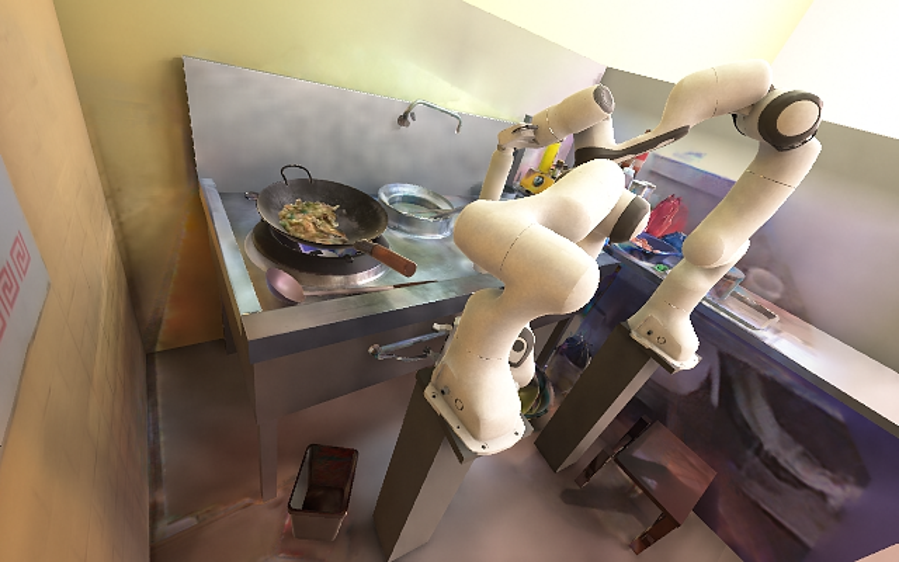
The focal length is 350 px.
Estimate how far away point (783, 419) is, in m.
1.20
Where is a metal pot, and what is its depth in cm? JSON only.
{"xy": [394, 195], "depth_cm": 142.8}
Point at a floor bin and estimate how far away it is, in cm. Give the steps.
Location: (326, 464)
Opposite edges: (293, 487), (349, 498)
Span in the image = √((349 − 293)² + (498 − 487)²) = 57 px
Actual span ≈ 16.4 cm
Depth = focal length × actual span / span in the image = 350 × 16.4 / 57 = 100.7 cm
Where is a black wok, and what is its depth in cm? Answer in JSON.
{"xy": [361, 212], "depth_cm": 113.5}
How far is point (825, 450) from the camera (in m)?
1.13
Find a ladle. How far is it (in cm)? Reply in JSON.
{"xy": [284, 284], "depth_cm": 84.8}
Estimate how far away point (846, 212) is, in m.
1.30
